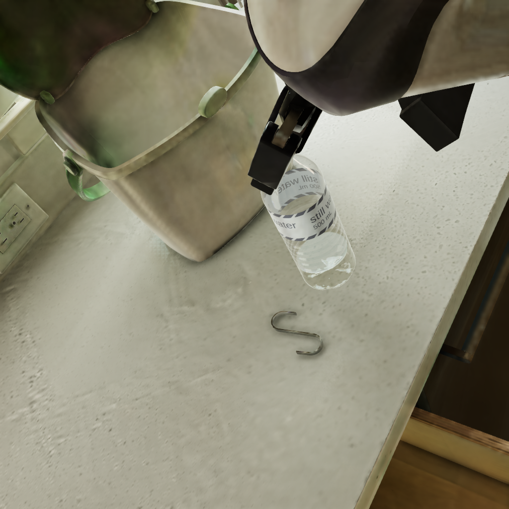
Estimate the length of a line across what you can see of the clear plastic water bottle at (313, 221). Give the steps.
Actual size ≈ 6.1 cm
Edge pixels: (282, 238), (336, 210)
Apparent size = √((336 − 282)² + (238 − 210)²) = 61 px
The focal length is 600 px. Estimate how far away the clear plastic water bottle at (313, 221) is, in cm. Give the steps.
Distance = focal length × actual size ÷ apparent size = 600 × 6.1 ÷ 61 = 60.0 cm
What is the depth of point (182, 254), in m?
0.775
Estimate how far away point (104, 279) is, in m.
0.821
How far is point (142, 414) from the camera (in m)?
0.657
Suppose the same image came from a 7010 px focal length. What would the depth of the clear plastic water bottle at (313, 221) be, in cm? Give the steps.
Distance = focal length × actual size ÷ apparent size = 7010 × 6.1 ÷ 61 = 701.0 cm
